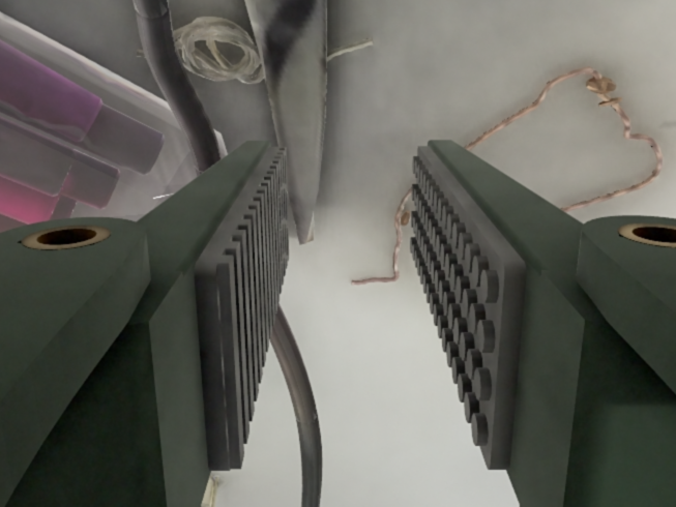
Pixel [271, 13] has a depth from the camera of 4.8 in.
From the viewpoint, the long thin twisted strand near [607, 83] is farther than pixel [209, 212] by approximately 2.6 in.
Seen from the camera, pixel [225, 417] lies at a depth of 2.5 in.
